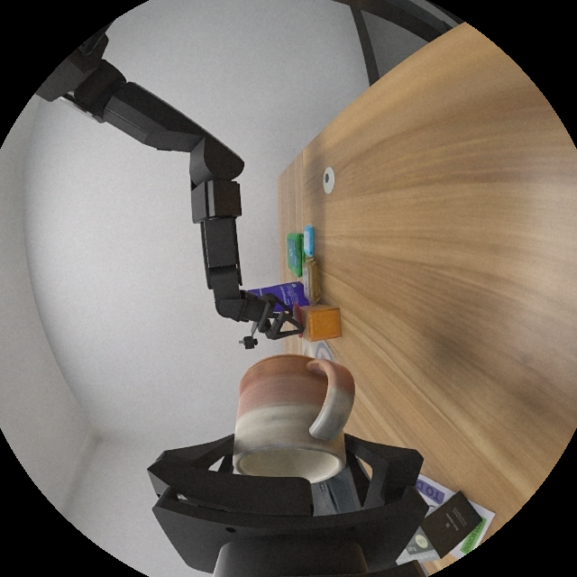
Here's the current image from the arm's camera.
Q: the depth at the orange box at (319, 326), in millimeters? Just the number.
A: 479
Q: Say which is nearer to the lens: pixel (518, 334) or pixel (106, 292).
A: pixel (518, 334)
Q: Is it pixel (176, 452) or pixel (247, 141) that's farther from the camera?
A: pixel (247, 141)
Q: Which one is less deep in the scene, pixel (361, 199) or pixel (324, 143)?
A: pixel (361, 199)
